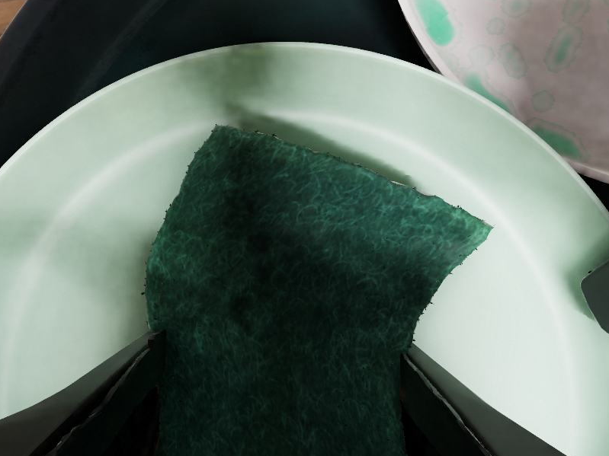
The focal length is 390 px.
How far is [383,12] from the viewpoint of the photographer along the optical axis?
0.14m

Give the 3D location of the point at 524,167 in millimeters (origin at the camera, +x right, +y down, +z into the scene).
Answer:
(58, -16, 108)

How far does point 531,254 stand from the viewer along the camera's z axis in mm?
116

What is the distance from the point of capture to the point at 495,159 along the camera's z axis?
0.368ft

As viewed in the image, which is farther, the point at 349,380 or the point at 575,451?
the point at 575,451

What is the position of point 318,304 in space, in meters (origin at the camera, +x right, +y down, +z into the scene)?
(0.003, 0.016, 0.082)

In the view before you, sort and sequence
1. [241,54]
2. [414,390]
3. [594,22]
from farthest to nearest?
[594,22] > [241,54] > [414,390]

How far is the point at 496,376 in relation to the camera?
0.11 metres

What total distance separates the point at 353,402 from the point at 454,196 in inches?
2.74

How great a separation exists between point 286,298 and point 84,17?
0.374ft

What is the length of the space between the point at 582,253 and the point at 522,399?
0.04 meters

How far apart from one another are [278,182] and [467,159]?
62mm

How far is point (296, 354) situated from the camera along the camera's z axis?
81 millimetres

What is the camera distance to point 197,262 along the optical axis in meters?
0.08

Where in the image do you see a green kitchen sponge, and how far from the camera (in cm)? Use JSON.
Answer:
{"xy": [283, 435], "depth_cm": 7.8}

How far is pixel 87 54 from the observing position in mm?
128

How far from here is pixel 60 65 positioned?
122mm
